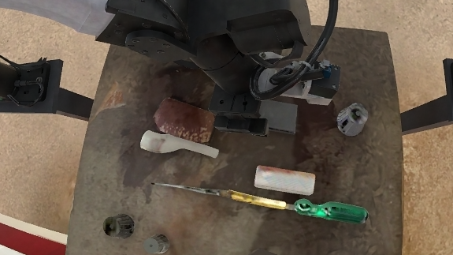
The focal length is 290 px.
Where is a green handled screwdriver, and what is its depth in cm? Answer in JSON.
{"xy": [303, 204], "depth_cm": 42.6}
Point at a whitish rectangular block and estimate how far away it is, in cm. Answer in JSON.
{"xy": [280, 181], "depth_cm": 44.2}
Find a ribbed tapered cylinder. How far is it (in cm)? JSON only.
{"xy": [119, 224], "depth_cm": 42.4}
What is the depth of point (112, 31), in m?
0.19
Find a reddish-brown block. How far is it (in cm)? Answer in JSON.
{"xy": [195, 123], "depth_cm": 49.6}
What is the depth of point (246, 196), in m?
0.45
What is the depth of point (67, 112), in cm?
59.0
